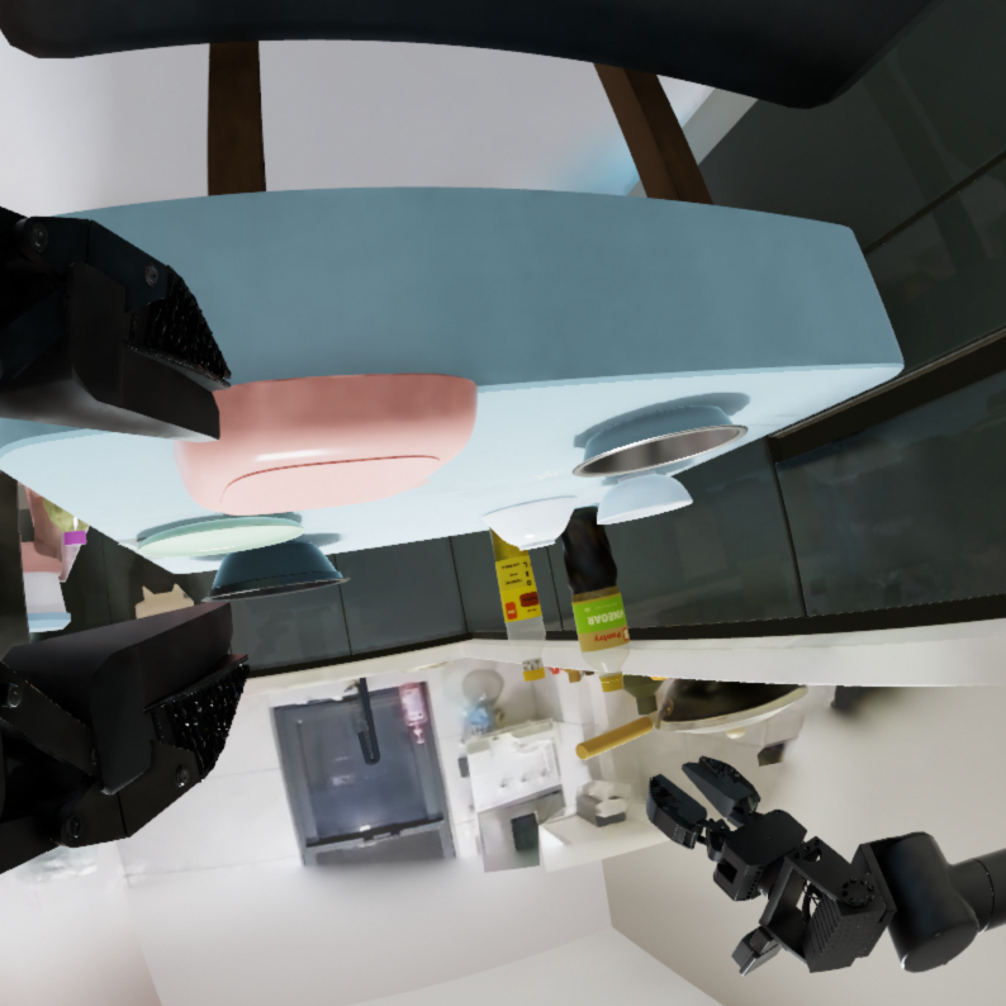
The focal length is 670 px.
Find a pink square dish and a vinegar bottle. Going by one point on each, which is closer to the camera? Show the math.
Pink square dish: pixel (319, 446), depth ≈ 23.8 cm
Vinegar bottle: pixel (598, 649), depth ≈ 80.9 cm
Compare the depths: 23.8 < 80.9
Answer: pink square dish
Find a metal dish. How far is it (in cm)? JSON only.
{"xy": [651, 431], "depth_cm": 38.0}
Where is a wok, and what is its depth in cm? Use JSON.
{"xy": [682, 701], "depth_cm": 117.0}
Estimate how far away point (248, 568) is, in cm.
61.9
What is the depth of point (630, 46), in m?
0.332
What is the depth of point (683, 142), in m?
0.453
